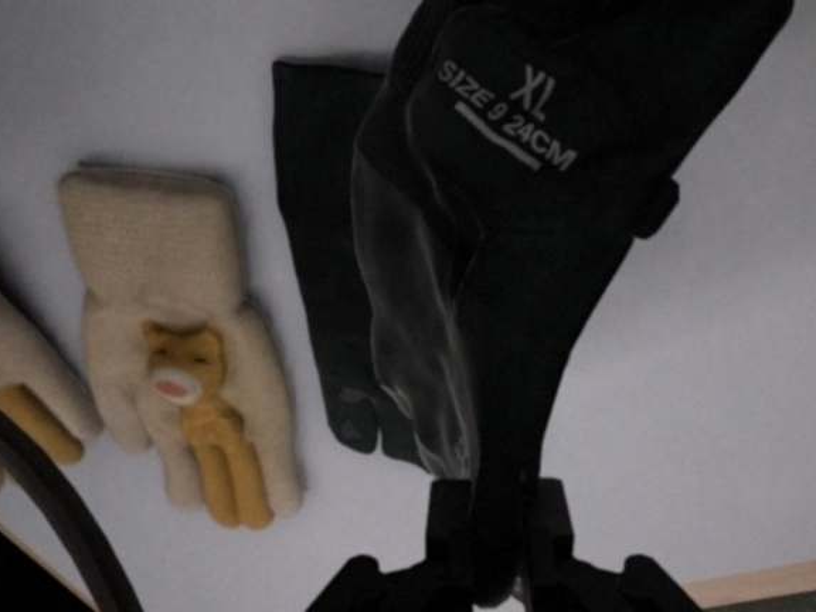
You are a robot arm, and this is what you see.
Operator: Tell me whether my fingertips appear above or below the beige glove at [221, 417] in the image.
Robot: below
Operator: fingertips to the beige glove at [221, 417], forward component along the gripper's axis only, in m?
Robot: 0.172
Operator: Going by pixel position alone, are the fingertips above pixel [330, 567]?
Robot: yes
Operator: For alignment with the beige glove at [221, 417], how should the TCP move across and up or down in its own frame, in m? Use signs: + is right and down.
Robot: [-0.118, 0.090]
